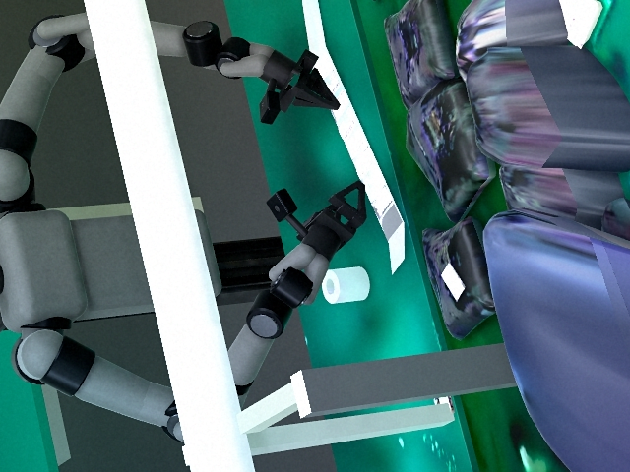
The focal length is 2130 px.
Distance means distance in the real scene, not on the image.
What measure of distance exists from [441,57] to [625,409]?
30.54 inches

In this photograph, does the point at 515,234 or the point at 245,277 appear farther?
the point at 245,277

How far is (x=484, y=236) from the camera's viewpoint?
301.6 cm

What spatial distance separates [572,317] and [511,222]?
0.565 feet

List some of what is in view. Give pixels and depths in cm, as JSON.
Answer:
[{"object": "packet", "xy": [461, 322], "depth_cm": 338.1}, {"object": "label roll", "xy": [342, 288], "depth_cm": 361.6}]

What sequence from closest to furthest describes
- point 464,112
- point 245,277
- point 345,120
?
point 464,112, point 345,120, point 245,277

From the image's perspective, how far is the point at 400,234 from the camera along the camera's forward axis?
139.52 inches

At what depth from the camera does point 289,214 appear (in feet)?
11.314

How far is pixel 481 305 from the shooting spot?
3314 millimetres

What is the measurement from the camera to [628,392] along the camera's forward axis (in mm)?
2822

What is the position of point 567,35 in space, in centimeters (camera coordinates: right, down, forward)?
(36.9, -29.3, 310.8)

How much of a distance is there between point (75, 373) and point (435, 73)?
78.9cm

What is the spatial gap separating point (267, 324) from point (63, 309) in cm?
43.9

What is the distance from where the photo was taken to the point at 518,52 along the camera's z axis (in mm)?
3116

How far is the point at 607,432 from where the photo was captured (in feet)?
9.369

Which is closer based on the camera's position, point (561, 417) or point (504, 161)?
point (561, 417)

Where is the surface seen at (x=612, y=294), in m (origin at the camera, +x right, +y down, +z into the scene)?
(0.399, 0.078, 2.850)

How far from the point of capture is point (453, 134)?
131.23 inches
